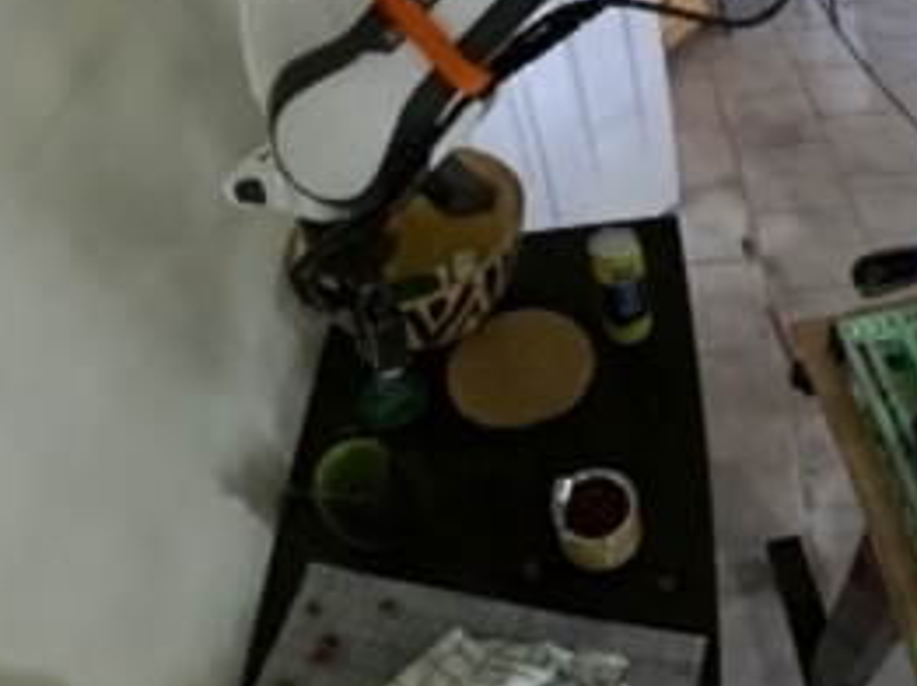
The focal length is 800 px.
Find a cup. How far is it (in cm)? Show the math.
Pixel: (386, 523)
Edges: (325, 451), (405, 531)
Span in pixels = sqrt((405 - 325)^2 + (531 - 451)^2) = 113 px
Real span ≈ 12.2 cm
Distance = focal length * real span / span in pixels = 800 * 12.2 / 113 = 86.4 cm
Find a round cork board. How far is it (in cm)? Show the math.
Pixel: (498, 365)
Edges: (451, 397), (587, 342)
Span in pixels = sqrt((587 - 451)^2 + (397 - 342)^2) = 147 px
Real span ≈ 17.9 cm
Distance = focal length * real span / span in pixels = 800 * 17.9 / 147 = 97.4 cm
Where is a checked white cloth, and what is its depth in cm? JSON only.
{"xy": [481, 684], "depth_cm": 68.4}
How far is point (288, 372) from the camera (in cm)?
101.1
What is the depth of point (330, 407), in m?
1.041
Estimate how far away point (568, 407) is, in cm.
91.8
